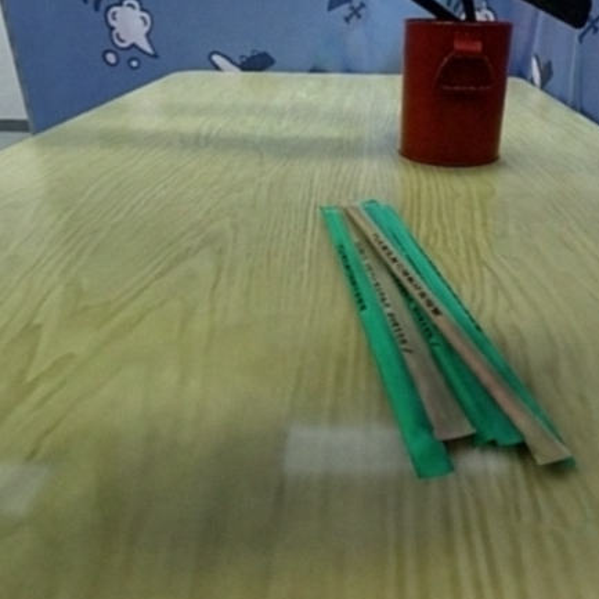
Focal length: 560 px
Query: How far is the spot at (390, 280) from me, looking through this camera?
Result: Approximately 289mm.
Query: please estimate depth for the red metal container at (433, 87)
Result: About 434mm.
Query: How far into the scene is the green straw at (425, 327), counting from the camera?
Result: Around 246mm.
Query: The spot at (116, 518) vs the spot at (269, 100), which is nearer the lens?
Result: Should be the spot at (116, 518).
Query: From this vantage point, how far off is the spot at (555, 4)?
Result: Estimated at 187mm.
